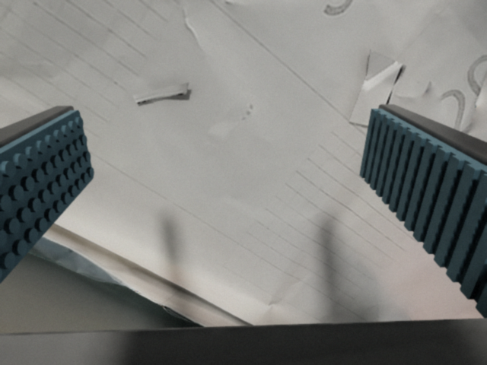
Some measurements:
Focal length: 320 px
Input: Compute the x-y correction (end-effector frame, no approach) needed to point the gripper at the small paper scrap seen at 388,77.
Output: 8.3 cm to the right, then 0.9 cm up
Input: I'm trying to aim at the small paper strip seen at 165,91 — tell me the sideways and up/down shift.
Output: 3.2 cm to the left, then 0.3 cm up
Input: Gripper pointing at the point at 399,82 with under 4 cm of offset from its axis? Write 1 for yes and 0 for no.
Output: 0
Input: What's the approach-axis offset to the small paper scrap seen at 388,77 from the fingertips?
Output: ~6.1 cm
Input: need to line up on the point at 409,50, how much each way
Output: 9.1 cm to the right, then 2.2 cm up
Input: Is the gripper currently to the right of the point at 343,199, so that it must move left? Write 1 for yes and 0 for no.
Output: 0
Input: Which direction, up or down in its own view, must the hand go to point right at the point at 343,199?
Output: Down
Input: What is the forward (approach-axis) distance from the jaw tips to the point at 399,82?
Output: ~6.3 cm
